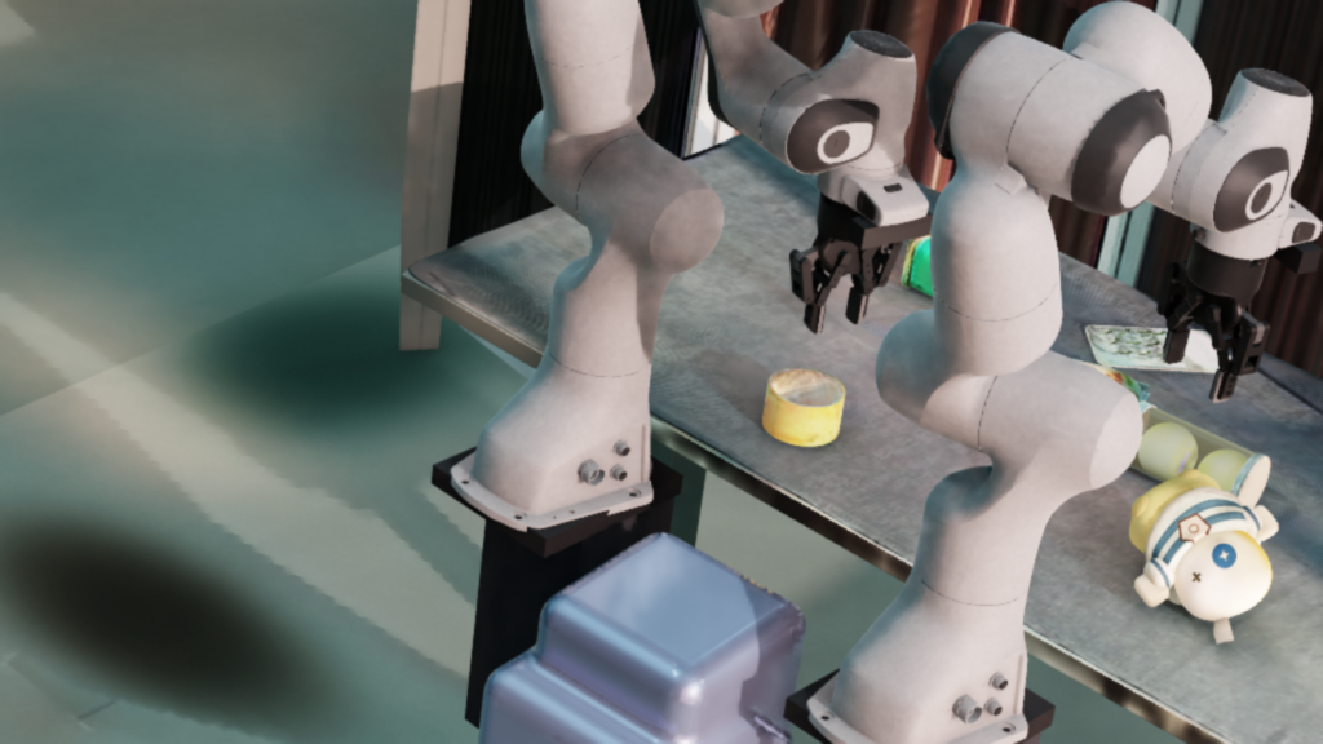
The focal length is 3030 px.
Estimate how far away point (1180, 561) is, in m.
3.101
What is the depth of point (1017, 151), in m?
2.508
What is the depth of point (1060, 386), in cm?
270.2
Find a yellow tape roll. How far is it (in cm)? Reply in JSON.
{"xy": [812, 412], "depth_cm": 330.1}
